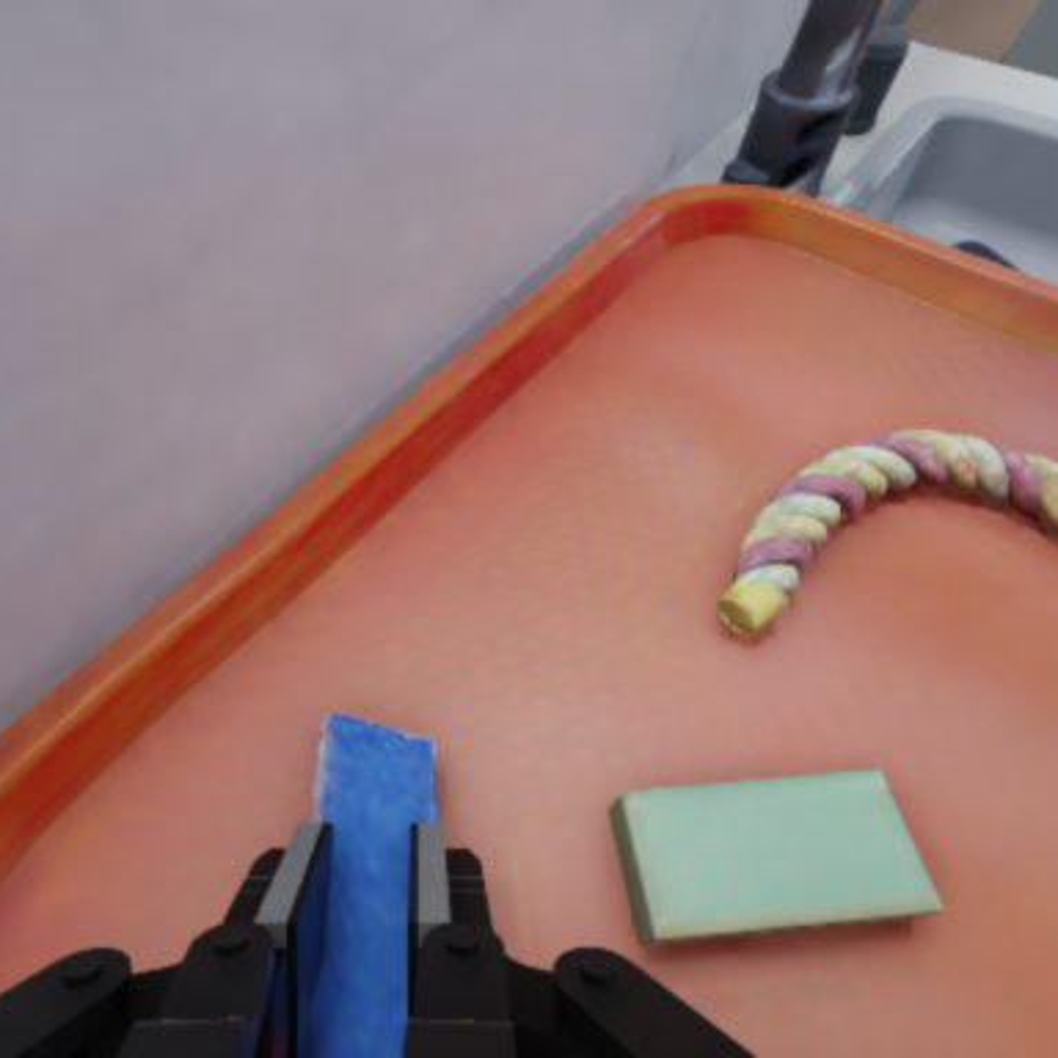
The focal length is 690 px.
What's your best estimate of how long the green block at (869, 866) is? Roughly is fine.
6 cm.

